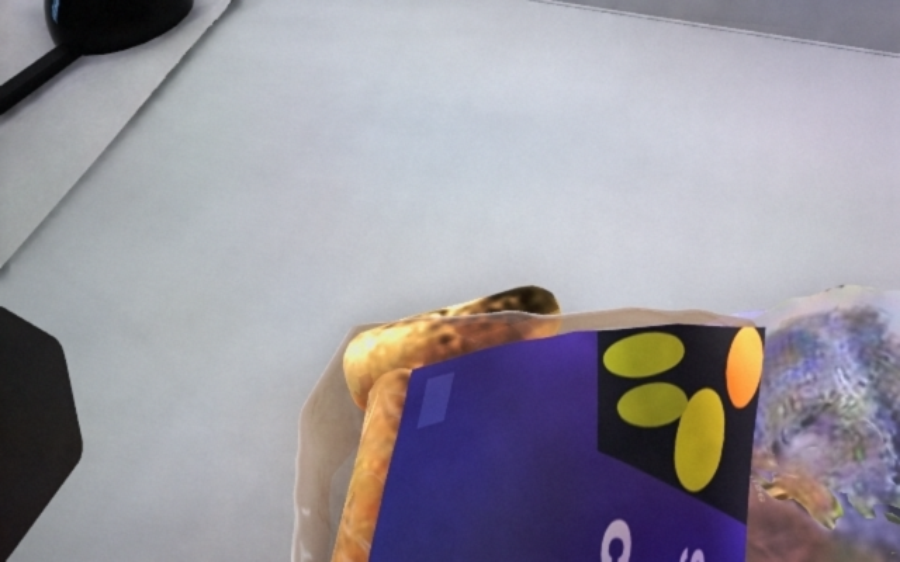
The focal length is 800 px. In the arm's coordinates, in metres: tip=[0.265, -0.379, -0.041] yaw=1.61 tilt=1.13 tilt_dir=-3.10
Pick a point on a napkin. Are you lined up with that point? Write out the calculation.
Napkin: at (38, 174)
Spot straight below the gripper: (484, 548)
Offset right in the image ≈ -0.107 m
Offset up in the image ≈ 0.115 m
Image right, in the arm's axes = (cos(yaw), sin(yaw)) = (cos(1.61), sin(1.61)) = (-0.039, 0.999)
Image up, in the arm's axes = (-sin(yaw), cos(yaw)) = (-0.999, -0.039)
Move = offset right × image right + offset up × image up = -0.107 × (-0.039, 0.999) + 0.115 × (-0.999, -0.039) = (-0.111, -0.111) m
New position = tip + move = (0.265, -0.379) + (-0.111, -0.111) = (0.154, -0.490) m
Distance to move = √((-0.111)² + (-0.111)²) = 0.157 m
Lined up (within 0.02 m)? 0.157 ≥ 0.02, so no
